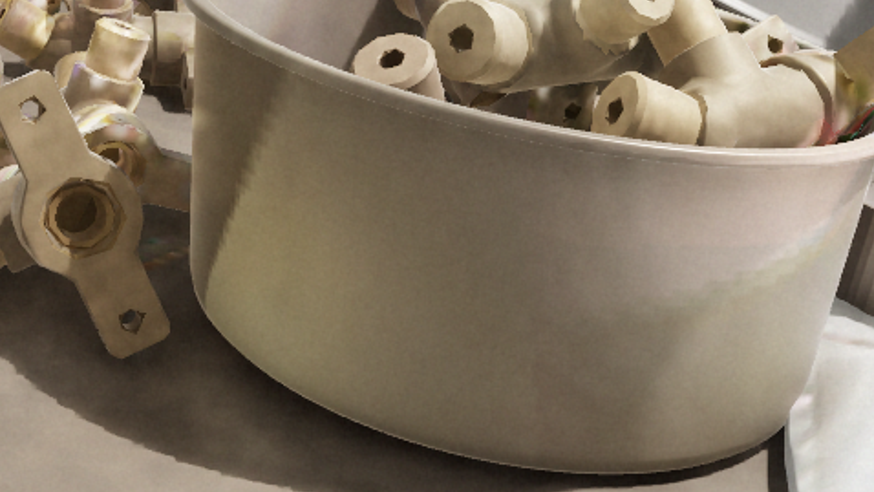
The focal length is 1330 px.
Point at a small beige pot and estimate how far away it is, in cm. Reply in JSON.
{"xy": [362, 246], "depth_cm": 15.2}
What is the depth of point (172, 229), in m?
0.211
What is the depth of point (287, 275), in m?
0.160
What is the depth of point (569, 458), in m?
0.159
